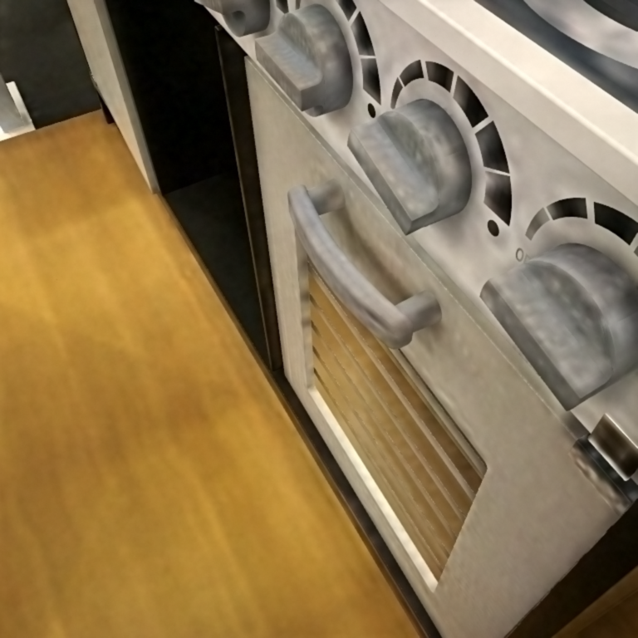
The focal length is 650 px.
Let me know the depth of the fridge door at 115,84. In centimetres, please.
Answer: approximately 68.4 cm
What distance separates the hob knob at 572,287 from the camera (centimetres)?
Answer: approximately 15.7 cm
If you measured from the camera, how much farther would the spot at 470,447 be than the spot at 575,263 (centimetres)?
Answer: approximately 14.7 cm
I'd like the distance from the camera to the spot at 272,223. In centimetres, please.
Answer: approximately 43.6 cm
